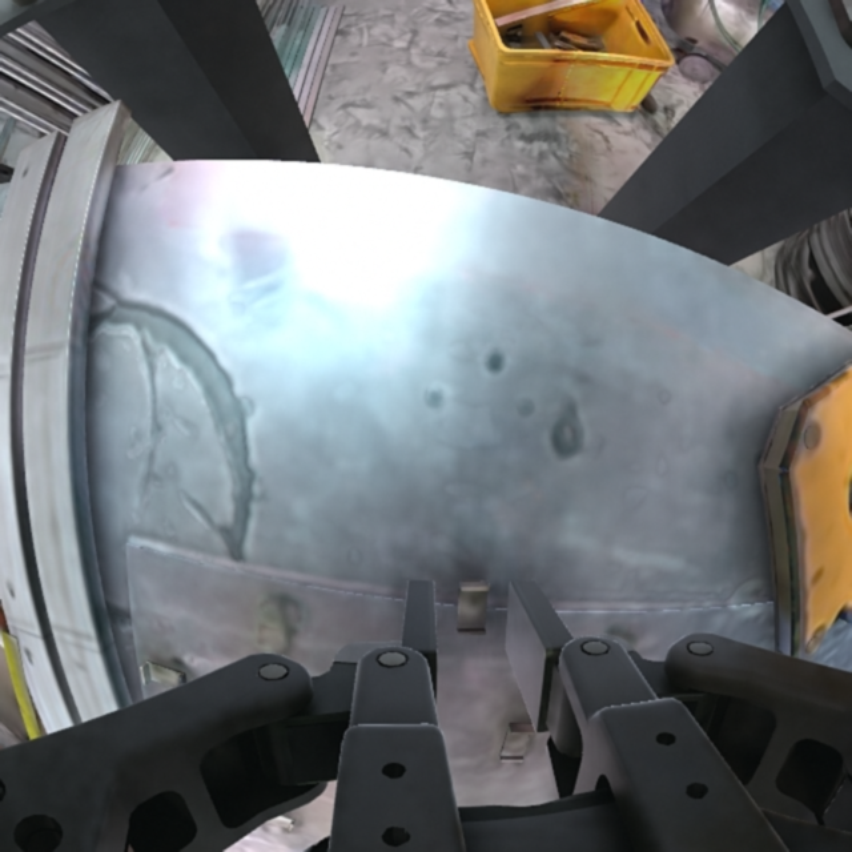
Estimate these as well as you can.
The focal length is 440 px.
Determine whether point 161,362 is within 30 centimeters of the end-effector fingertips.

Yes

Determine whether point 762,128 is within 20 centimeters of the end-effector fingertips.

No

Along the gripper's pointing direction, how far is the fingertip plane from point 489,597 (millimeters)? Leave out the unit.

10

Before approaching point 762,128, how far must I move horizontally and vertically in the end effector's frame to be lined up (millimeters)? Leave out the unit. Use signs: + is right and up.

271, 298

